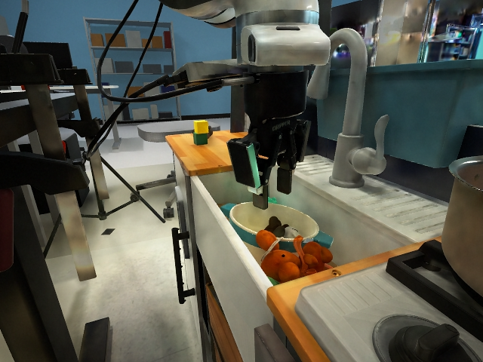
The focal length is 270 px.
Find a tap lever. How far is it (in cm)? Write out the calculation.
Pixel: (378, 135)
Edge pixels: (376, 159), (383, 116)
Span in the image = √((383 − 376)² + (159 − 116)²) = 44 px
Actual span ≈ 5.3 cm
Distance from the camera = focal length × actual span ÷ span in the image = 270 × 5.3 ÷ 44 = 32.5 cm
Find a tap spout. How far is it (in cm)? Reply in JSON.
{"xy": [347, 35], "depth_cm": 35.8}
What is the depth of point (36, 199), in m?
1.589
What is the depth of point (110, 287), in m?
1.024
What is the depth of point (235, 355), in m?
0.436
